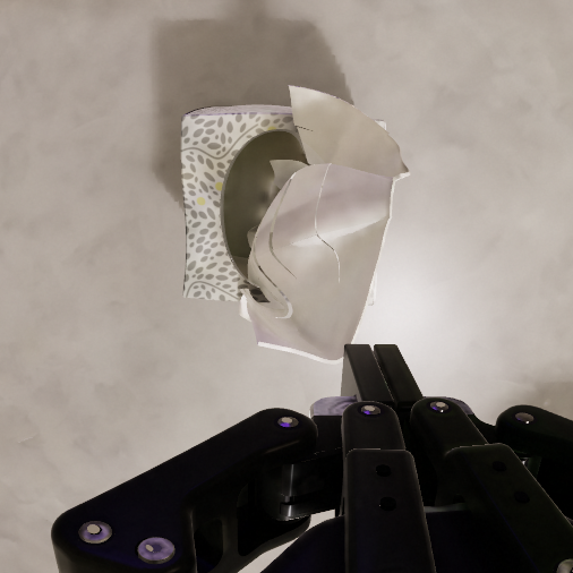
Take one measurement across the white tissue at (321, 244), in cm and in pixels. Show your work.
Real size ≈ 11.7 cm
Endpoints: (296, 353), (354, 106)
Size in the image = √((354 - 296)² + (353 - 106)²) = 254 px
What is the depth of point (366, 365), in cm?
15.0
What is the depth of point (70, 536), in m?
0.076
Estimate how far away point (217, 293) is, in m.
0.336
